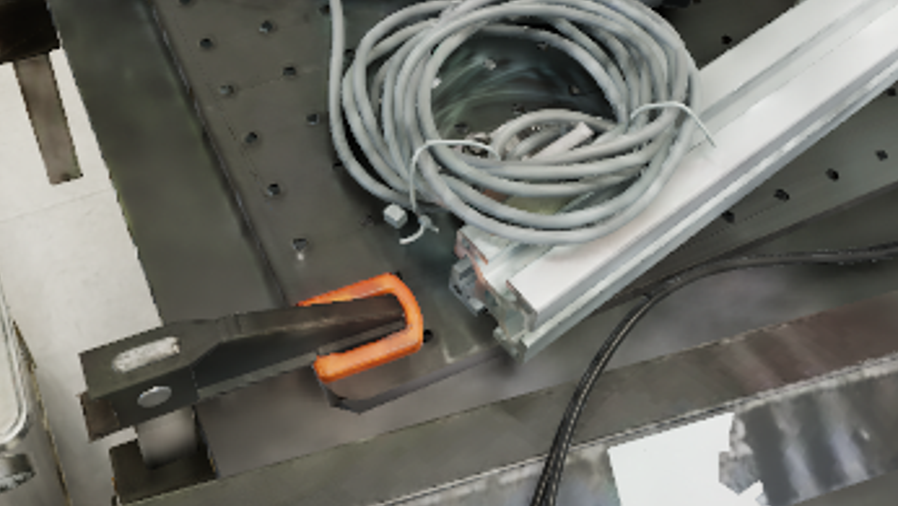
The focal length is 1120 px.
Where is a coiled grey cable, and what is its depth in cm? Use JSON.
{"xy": [400, 144], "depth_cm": 38.9}
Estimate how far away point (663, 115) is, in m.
0.38
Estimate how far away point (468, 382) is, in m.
0.39
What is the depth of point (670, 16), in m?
0.48
